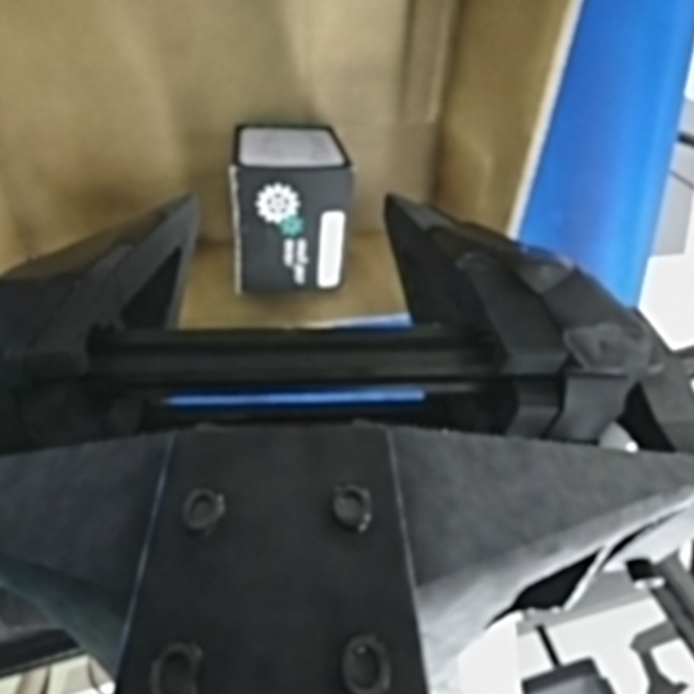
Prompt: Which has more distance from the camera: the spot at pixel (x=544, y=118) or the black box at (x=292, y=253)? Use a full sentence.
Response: For the black box at (x=292, y=253) versus the spot at pixel (x=544, y=118), the deeper object is the black box at (x=292, y=253).

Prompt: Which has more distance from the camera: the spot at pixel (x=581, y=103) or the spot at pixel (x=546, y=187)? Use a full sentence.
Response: For the spot at pixel (x=546, y=187) versus the spot at pixel (x=581, y=103), the deeper object is the spot at pixel (x=546, y=187).

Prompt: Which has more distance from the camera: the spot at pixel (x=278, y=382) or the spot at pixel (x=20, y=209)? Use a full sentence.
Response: For the spot at pixel (x=20, y=209) versus the spot at pixel (x=278, y=382), the deeper object is the spot at pixel (x=20, y=209).

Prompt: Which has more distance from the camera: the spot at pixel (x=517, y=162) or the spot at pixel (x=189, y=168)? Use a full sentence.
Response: For the spot at pixel (x=189, y=168) versus the spot at pixel (x=517, y=162), the deeper object is the spot at pixel (x=189, y=168).

